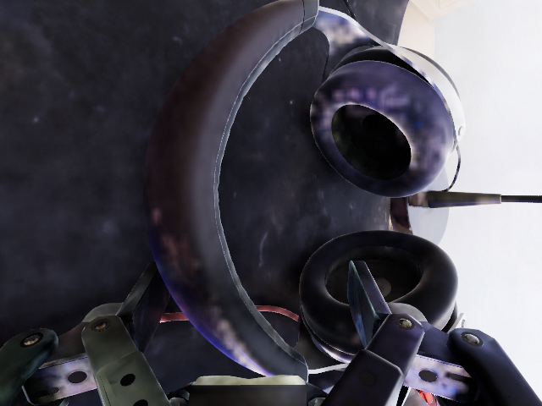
Of pixel 386,376 and pixel 94,385, the one with the larger depth is pixel 94,385.
Pixel 406,199 has a depth from the camera of 31.4 cm.
Measured from the camera, pixel 393,308 is 11.4 cm away.
The direct distance between pixel 406,199 and pixel 248,384 works out to 27.8 cm.
Comparing pixel 379,316 and pixel 248,384, the smaller distance from the camera belongs to pixel 248,384.
